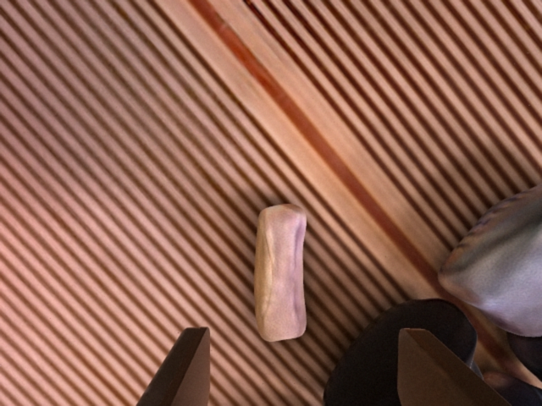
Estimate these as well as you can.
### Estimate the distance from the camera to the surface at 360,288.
The camera is 13.9 centimetres from the surface at 360,288.

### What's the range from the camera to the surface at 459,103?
Estimated at 13.2 centimetres.

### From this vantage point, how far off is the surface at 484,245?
Roughly 11.5 centimetres.

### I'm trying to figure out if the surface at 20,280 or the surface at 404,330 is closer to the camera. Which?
The surface at 404,330 sits closer.

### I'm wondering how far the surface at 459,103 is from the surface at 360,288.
Around 12.0 centimetres.

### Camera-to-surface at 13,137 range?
13.4 centimetres or so.

